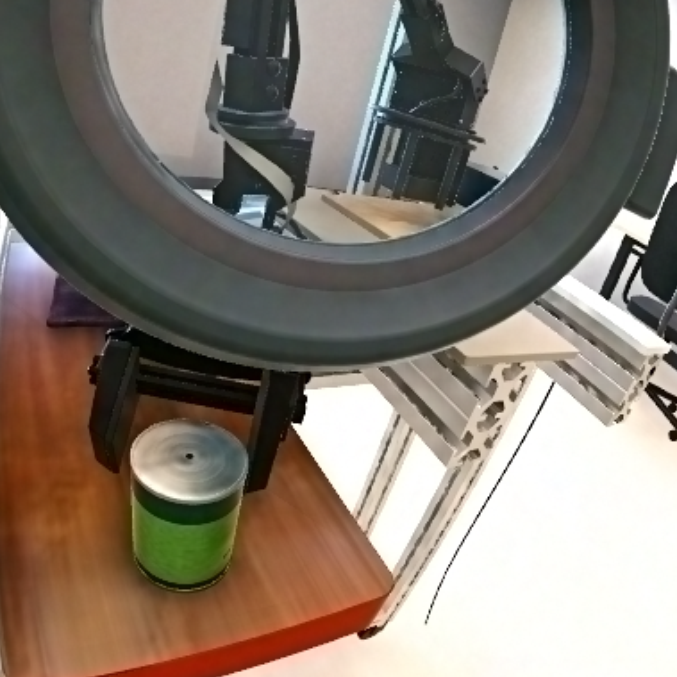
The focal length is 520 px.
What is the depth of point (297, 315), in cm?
15.1
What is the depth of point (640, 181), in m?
0.15
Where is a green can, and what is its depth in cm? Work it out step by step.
Position in the image: (209, 468)
Opposite edges: (132, 505), (241, 505)
Size in pixels = 241 - 132 = 109 px
Physical size ~ 4.0 cm
Depth = focal length * physical size / size in pixels = 520 * 4.0 / 109 = 19.1 cm
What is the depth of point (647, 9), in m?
0.11
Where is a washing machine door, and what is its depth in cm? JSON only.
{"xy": [318, 113], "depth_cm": 13.1}
